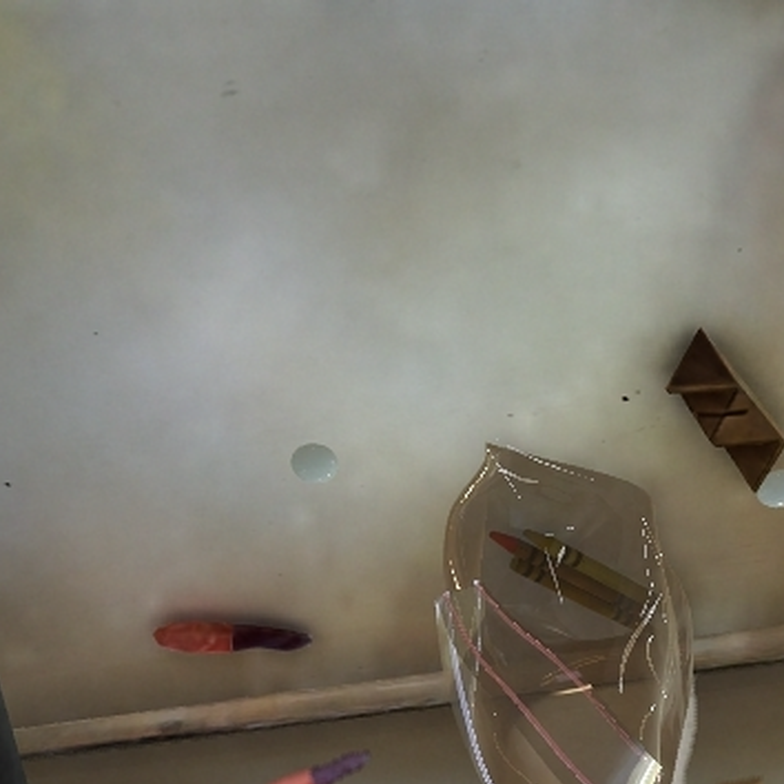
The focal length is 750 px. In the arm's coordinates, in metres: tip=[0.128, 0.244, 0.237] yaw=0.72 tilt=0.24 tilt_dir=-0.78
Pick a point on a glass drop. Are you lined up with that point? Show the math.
Glass drop: pixel (774, 490)
Going straight down, the gripper lands at: (469, 128)
Error right in the picture ~ 0.127 m
Error up in the picture ~ -0.142 m
Picture right, in the arm's axes = (cos(yaw), sin(yaw)) = (cos(0.72), sin(0.72)) = (0.752, 0.659)
Picture up, in the arm's axes = (-sin(yaw), cos(yaw)) = (-0.659, 0.752)
Move = error right * picture right + error up * picture up = 0.127 * (0.752, 0.659) + (-0.142) * (-0.659, 0.752) = (0.189, -0.023) m
Target = tip + move = (0.128, 0.244) + (0.189, -0.023) = (0.317, 0.221) m
Length of the move = sqrt(0.189**2 + (-0.023)**2) = 0.190 m
Lined up (within 0.02 m)? 0.190 >= 0.02, so no
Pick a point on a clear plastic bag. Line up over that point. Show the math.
Clear plastic bag: pixel (588, 714)
Going straight down, the gripper lands at: (469, 128)
Error right in the picture ~ 0.037 m
Error up in the picture ~ -0.151 m
Picture right, in the arm's axes = (cos(yaw), sin(yaw)) = (cos(0.72), sin(0.72)) = (0.752, 0.659)
Picture up, in the arm's axes = (-sin(yaw), cos(yaw)) = (-0.659, 0.752)
Move = error right * picture right + error up * picture up = 0.037 * (0.752, 0.659) + (-0.151) * (-0.659, 0.752) = (0.127, -0.089) m
Target = tip + move = (0.128, 0.244) + (0.127, -0.089) = (0.255, 0.155) m
Length of the move = sqrt(0.127**2 + (-0.089)**2) = 0.155 m
Lined up already (within 0.02 m)? 0.155 >= 0.02, so no
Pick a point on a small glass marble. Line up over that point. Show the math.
Small glass marble: pixel (313, 461)
Going straight down, the gripper lands at: (469, 128)
Error right in the picture ~ -0.061 m
Error up in the picture ~ -0.124 m
Picture right, in the arm's axes = (cos(yaw), sin(yaw)) = (cos(0.72), sin(0.72)) = (0.752, 0.659)
Picture up, in the arm's axes = (-sin(yaw), cos(yaw)) = (-0.659, 0.752)
Move = error right * picture right + error up * picture up = -0.061 * (0.752, 0.659) + (-0.124) * (-0.659, 0.752) = (0.036, -0.133) m
Target = tip + move = (0.128, 0.244) + (0.036, -0.133) = (0.164, 0.111) m
Length of the move = sqrt(0.036**2 + (-0.133)**2) = 0.138 m
Lined up already (within 0.02 m)? 0.138 >= 0.02, so no
